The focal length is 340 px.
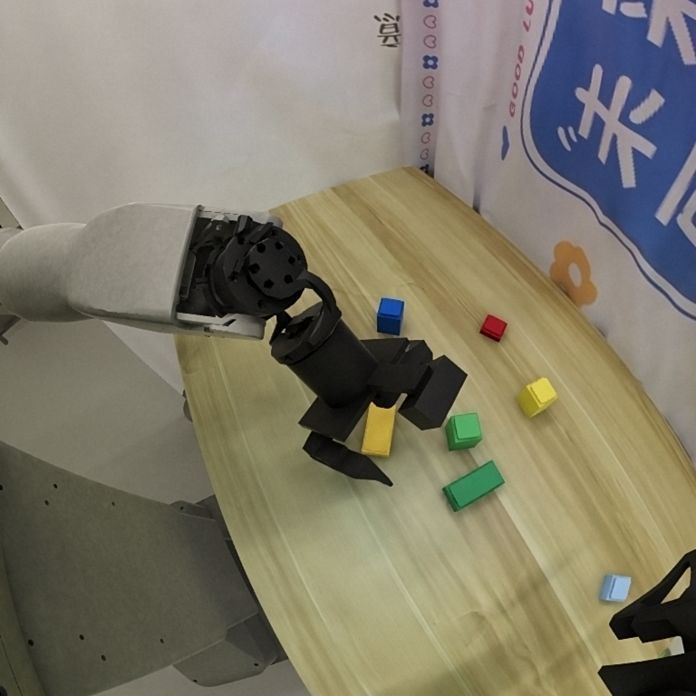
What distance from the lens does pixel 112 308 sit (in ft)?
0.65

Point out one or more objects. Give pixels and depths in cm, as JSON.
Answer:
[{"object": "green square brick", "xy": [468, 433], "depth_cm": 34.5}, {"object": "yellow long flat block", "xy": [372, 439], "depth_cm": 38.2}, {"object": "dark green long brick", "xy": [488, 481], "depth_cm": 33.3}, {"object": "light blue square brick", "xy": [617, 594], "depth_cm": 23.2}, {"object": "yellow square brick", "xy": [541, 394], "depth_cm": 35.8}]

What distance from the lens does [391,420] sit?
39.7cm

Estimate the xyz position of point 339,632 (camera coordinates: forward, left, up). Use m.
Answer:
(0.279, 0.009, -0.307)

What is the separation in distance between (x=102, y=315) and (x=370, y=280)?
15.60 inches

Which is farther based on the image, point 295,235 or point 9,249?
point 295,235

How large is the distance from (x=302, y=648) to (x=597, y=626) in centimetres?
35.2

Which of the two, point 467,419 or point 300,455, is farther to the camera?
point 300,455

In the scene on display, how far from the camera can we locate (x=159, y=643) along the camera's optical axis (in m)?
0.17

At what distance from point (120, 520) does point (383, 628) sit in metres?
0.29

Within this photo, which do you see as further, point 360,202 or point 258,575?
point 360,202

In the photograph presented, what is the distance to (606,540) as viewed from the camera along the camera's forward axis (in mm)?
288

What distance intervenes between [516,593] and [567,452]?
185 mm

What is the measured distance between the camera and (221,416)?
427mm

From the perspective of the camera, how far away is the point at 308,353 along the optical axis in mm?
246

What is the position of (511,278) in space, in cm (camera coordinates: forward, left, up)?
(50.8, -26.8, 11.4)

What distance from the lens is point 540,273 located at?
0.51 metres

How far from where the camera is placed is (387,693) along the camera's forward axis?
0.762 ft
